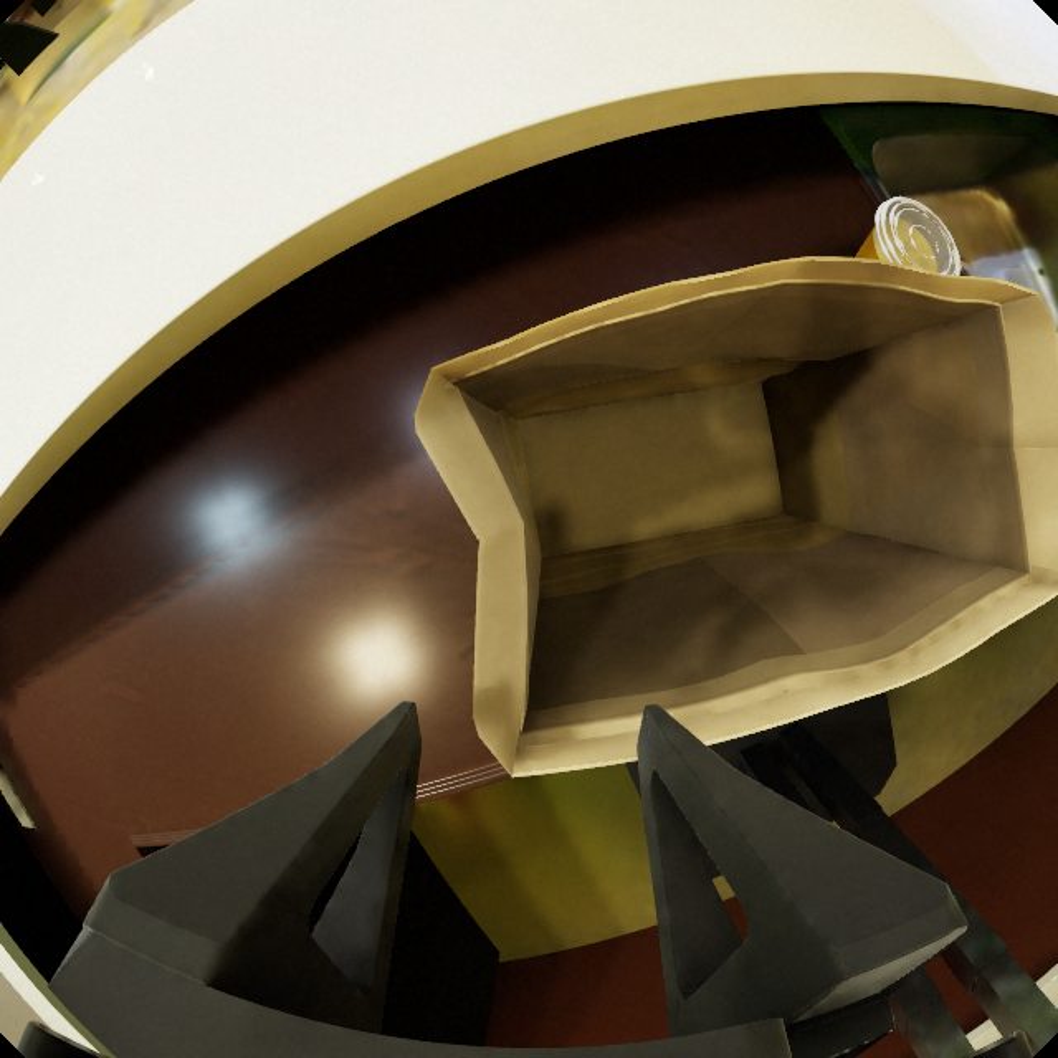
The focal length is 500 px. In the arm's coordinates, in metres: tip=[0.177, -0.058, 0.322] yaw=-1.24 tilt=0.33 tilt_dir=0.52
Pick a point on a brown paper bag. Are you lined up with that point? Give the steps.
Brown paper bag: pixel (716, 467)
Spot straight below the gripper: (553, 565)
Error right in the picture ≈ 0.129 m
Error up in the picture ≈ 0.076 m
Picture right, in the arm's axes = (cos(yaw), sin(yaw)) = (cos(-1.24), sin(-1.24)) = (0.325, -0.946)
Picture up, in the arm's axes = (-sin(yaw), cos(yaw)) = (0.946, 0.325)
Move = error right × picture right + error up × picture up = 0.129 × (0.325, -0.946) + 0.076 × (0.946, 0.325) = (0.114, -0.097) m
Goal = tip + move = (0.177, -0.058) + (0.114, -0.097) = (0.291, -0.155) m
Distance to move = √(0.114² + (-0.097)²) = 0.150 m
Lined up (within 0.02 m)? 0.150 ≥ 0.02, so no
